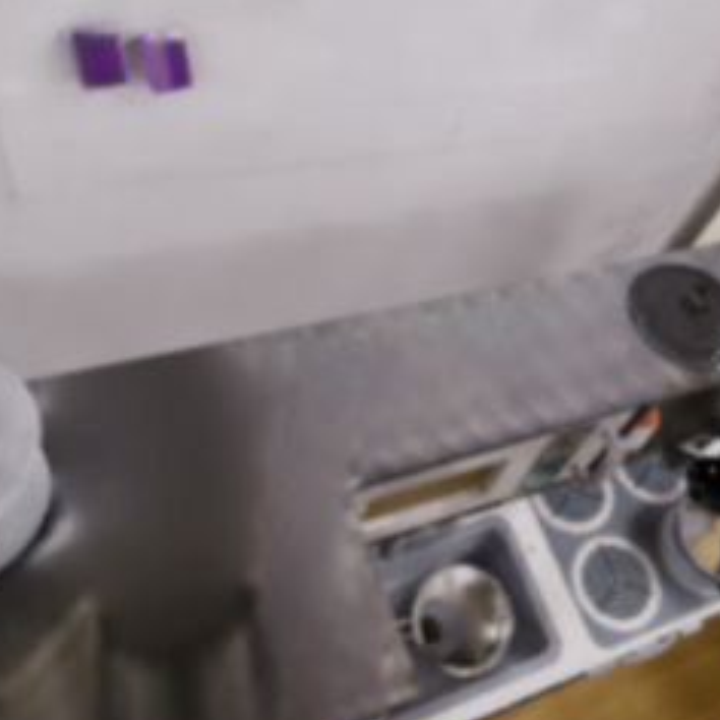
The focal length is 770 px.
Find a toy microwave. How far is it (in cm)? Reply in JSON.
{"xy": [507, 462], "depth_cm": 66.6}
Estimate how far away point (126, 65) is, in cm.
60.6
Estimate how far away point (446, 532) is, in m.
0.94
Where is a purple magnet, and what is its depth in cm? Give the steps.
Position in the image: (154, 47)
Endpoints: (159, 30), (172, 91)
Size in pixels = sqrt((172 - 159)^2 + (91 - 30)^2) = 62 px
True size ≈ 5.0 cm
Depth = focal length * true size / size in pixels = 770 * 5.0 / 62 = 62.1 cm
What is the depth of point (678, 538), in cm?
95.6
